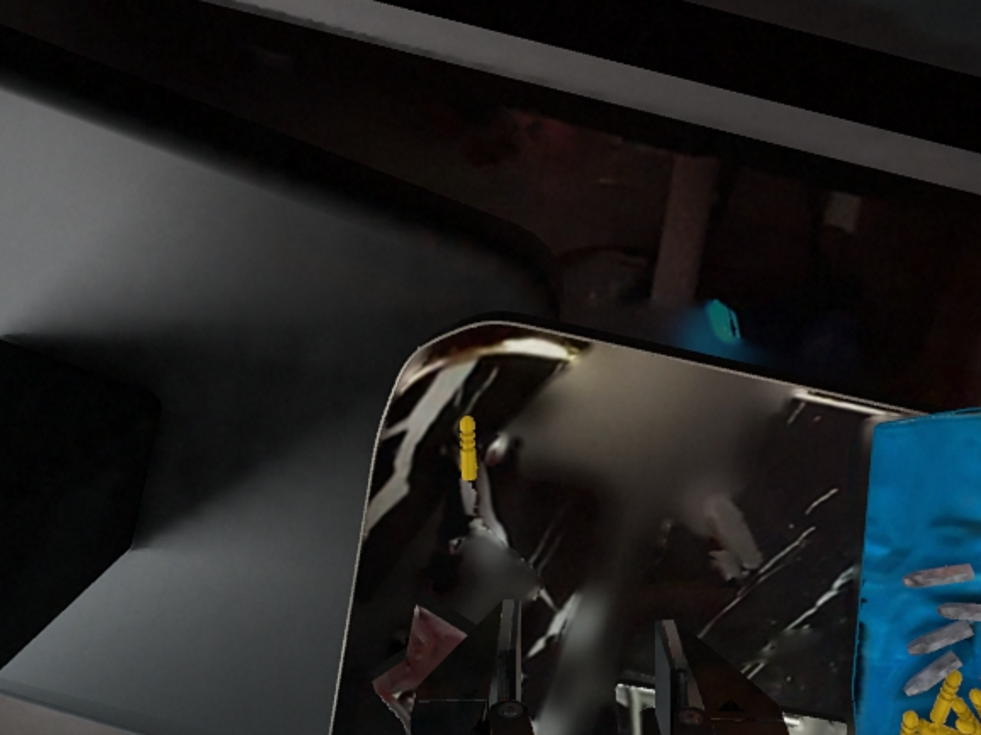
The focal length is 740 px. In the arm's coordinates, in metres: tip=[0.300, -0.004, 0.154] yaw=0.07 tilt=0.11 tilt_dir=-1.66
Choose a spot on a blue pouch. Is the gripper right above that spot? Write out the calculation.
Blue pouch: pixel (956, 479)
Going straight down, the gripper lands at: (581, 500)
Error right in the image ≈ 0.128 m
Error up in the image ≈ 0.014 m
Image right, in the arm's axes = (cos(yaw), sin(yaw)) = (cos(0.07), sin(0.07)) = (0.998, 0.070)
Image up, in the arm's axes = (-sin(yaw), cos(yaw)) = (-0.070, 0.998)
Move = error right × image right + error up × image up = 0.128 × (0.998, 0.070) + 0.014 × (-0.070, 0.998) = (0.127, 0.023) m
New position = tip + move = (0.300, -0.004) + (0.127, 0.023) = (0.427, 0.019) m
Length of the move = √(0.127² + 0.023²) = 0.129 m
Lined up (within 0.02 m)? 0.129 ≥ 0.02, so no
